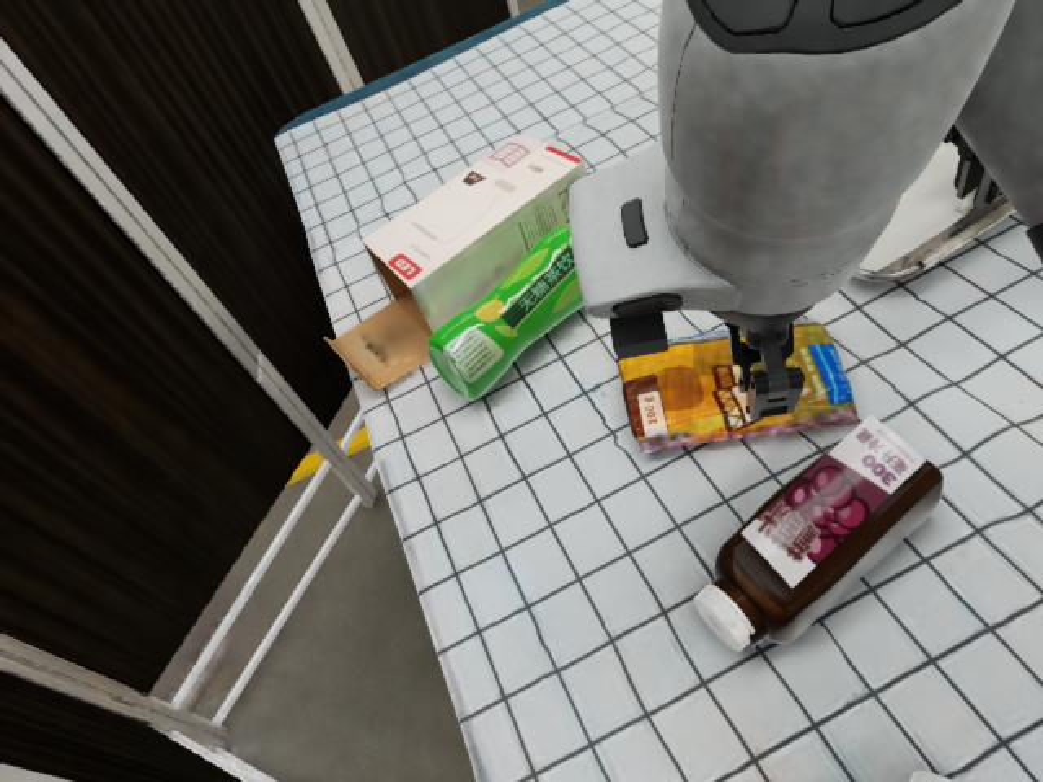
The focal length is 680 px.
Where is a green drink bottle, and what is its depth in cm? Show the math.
Location: (465, 352)
Endpoints: (493, 288), (538, 338)
Span in pixels = √((538 − 493)² + (338 − 288)²) = 67 px
Physical span ≈ 5.8 cm
Depth = focal length × physical span / span in pixels = 680 × 5.8 / 67 = 58.9 cm
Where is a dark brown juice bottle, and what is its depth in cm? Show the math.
Location: (773, 571)
Endpoints: (739, 607), (912, 449)
Span in pixels = √((912 − 739)² + (607 − 449)²) = 234 px
Physical span ≈ 14.1 cm
Depth = focal length × physical span / span in pixels = 680 × 14.1 / 234 = 41.0 cm
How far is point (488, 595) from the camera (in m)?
0.477
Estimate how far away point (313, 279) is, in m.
1.253
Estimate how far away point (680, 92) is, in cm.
18.4
